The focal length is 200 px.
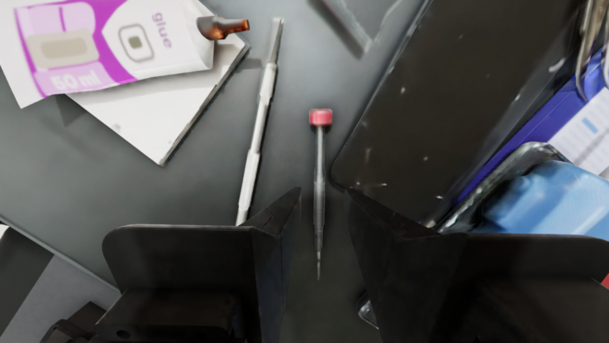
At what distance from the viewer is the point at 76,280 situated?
0.158 m

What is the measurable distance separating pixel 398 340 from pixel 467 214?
10.3 cm

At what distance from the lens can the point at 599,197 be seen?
0.310 feet

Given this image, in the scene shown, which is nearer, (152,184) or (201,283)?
(201,283)

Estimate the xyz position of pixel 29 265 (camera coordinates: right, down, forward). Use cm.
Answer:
(-64.7, 22.1, 47.3)

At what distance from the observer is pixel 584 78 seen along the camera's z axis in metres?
0.113

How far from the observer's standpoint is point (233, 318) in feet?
0.126

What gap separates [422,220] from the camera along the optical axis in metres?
0.137

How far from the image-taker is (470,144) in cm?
12.7

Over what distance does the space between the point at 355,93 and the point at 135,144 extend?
0.143m

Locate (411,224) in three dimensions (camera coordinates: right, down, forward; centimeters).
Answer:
(3.5, 1.7, 6.5)

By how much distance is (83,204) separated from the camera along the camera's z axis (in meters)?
0.142

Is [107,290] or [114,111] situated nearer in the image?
[114,111]

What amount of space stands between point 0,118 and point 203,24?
157 millimetres

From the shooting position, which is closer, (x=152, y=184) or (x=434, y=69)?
(x=434, y=69)

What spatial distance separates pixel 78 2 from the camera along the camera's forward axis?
0.100 metres

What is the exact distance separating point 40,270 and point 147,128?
68.6cm
